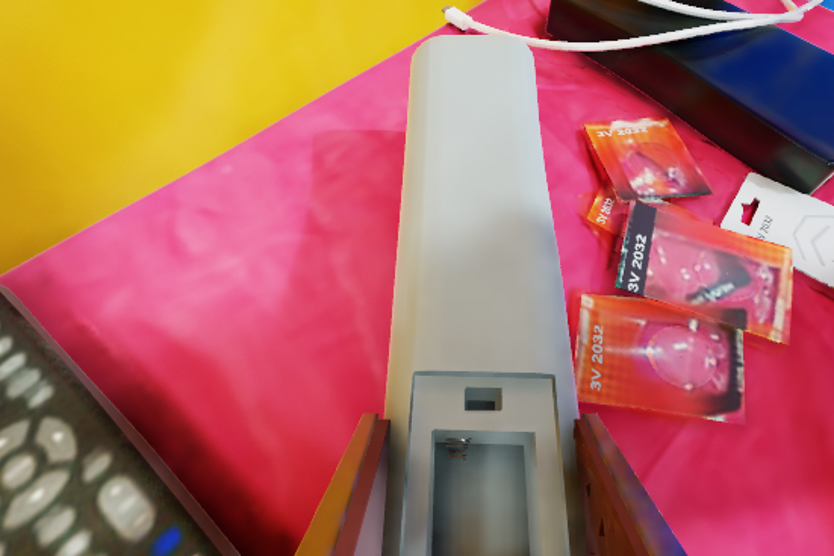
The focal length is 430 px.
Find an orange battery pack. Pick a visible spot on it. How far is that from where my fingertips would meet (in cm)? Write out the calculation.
Where the fingertips would meet: at (479, 455), depth: about 10.3 cm
Orange battery pack: at (749, 290), depth: about 16.3 cm
Forward = object depth - fingertip depth = 16.3 - 10.3 = 6.0 cm
Right of the fingertips: about 10.5 cm
Down from the fingertips: about -4.3 cm
Total distance = sqrt(forward^2 + right^2 + down^2) = sqrt(6.0^2 + 10.5^2 + (-4.3)^2) = 12.8 cm
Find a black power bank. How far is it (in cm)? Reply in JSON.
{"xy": [774, 76], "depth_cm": 19.7}
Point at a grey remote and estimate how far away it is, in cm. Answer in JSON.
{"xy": [501, 335], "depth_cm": 10.6}
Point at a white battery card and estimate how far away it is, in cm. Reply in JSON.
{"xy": [796, 224], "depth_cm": 18.5}
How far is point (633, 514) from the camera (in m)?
0.07
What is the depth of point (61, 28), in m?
0.16
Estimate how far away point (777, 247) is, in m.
0.17
